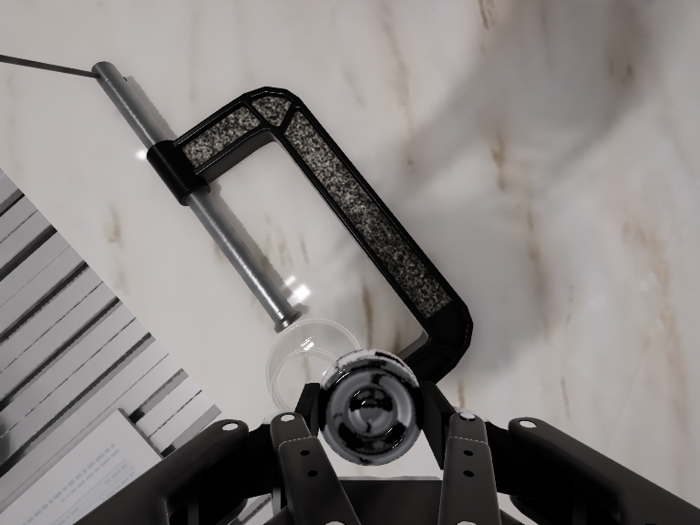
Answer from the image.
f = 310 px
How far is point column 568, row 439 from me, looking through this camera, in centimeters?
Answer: 9.5 centimeters.
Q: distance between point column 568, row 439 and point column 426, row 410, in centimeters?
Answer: 5.8 centimeters.
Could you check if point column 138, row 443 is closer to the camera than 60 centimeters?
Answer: Yes.
